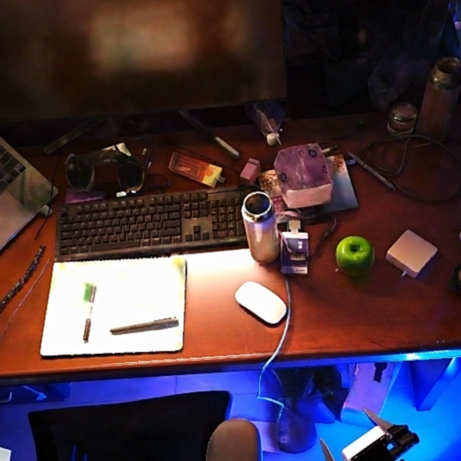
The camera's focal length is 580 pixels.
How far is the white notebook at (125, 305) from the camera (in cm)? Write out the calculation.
Actual size ≈ 30.6 cm
Endpoints: (47, 309), (185, 303)
Size in pixels = √((185 − 47)² + (309 − 303)²) = 138 px
Distance from the camera = focal length × actual size / size in pixels = 580 × 30.6 / 138 = 128.6 cm
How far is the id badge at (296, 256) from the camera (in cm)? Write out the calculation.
Actual size ≈ 5.9 cm
Endpoints: (280, 256), (308, 256)
Size in pixels = 308 − 280 = 28 px
Distance from the camera = focal length × actual size / size in pixels = 580 × 5.9 / 28 = 122.2 cm
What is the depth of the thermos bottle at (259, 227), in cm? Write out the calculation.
Actual size ≈ 6.4 cm
Endpoints: (245, 229), (277, 226)
Size in pixels = √((277 − 245)² + (229 − 226)²) = 32 px
Distance from the camera = focal length × actual size / size in pixels = 580 × 6.4 / 32 = 116.0 cm
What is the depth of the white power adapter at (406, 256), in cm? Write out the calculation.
Actual size ≈ 8.2 cm
Endpoints: (398, 267), (423, 238)
Size in pixels = √((423 − 398)² + (267 − 238)²) = 38 px
Distance from the camera = focal length × actual size / size in pixels = 580 × 8.2 / 38 = 125.2 cm
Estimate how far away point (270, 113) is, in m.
1.445
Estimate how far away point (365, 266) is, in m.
1.184
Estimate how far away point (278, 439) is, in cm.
180.8
